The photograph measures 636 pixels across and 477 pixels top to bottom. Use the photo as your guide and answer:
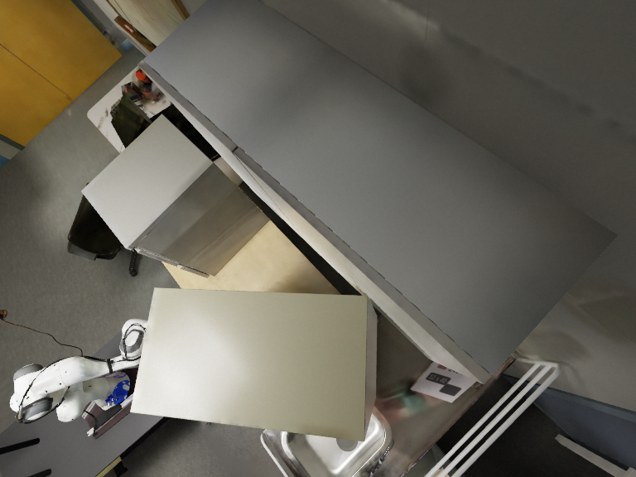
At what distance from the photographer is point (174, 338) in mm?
1087

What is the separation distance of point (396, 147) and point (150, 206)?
1.089 m

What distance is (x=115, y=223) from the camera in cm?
137.2

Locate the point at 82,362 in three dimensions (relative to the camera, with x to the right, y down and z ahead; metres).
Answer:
(-0.980, 0.515, 1.429)

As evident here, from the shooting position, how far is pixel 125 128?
6.316 feet

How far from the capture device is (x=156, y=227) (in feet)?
4.507

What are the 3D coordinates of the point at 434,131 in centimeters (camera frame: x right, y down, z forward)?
(21.3, -19.6, 62.8)

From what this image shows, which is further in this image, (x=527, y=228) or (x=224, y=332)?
(x=224, y=332)

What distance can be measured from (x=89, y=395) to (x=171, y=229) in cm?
104.4

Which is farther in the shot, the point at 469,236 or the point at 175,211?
the point at 175,211

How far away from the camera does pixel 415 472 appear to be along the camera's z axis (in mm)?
1731

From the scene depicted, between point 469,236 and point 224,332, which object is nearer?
point 469,236

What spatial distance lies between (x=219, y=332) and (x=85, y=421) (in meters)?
1.670

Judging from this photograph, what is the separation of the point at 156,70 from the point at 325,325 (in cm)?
79.2

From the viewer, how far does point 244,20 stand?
80.1 centimetres

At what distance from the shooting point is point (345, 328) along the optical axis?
39.04 inches

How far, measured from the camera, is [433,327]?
536mm

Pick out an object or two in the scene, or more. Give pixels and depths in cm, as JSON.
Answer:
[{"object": "light gray file cabinet", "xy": [184, 198], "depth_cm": 137.7}, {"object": "wall cupboard door", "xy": [218, 139], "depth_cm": 72.0}, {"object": "beige file cabinet", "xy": [266, 357], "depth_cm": 101.3}]
